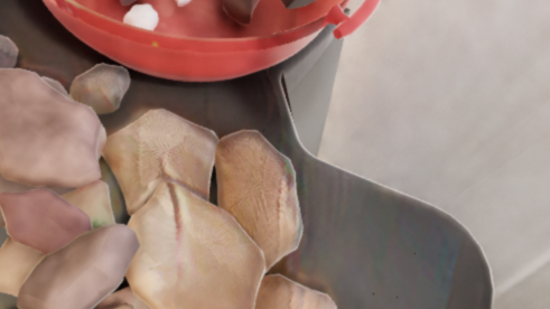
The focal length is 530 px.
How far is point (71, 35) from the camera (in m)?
0.219
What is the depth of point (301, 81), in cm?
27.3
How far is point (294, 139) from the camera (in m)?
0.211
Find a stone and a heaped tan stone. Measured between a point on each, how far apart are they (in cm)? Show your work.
Stone: at (65, 280), depth ≈ 12.8 cm
Heaped tan stone: at (215, 269), depth ≈ 14.4 cm
Difference in the image plane ≈ 3.4 cm
Depth difference = 14.4 − 12.8 = 1.6 cm
Straight-line distance = √(difference in the image plane² + depth difference²) = √(3.4² + 1.6²) = 3.8 cm
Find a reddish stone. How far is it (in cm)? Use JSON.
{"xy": [56, 223], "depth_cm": 14.5}
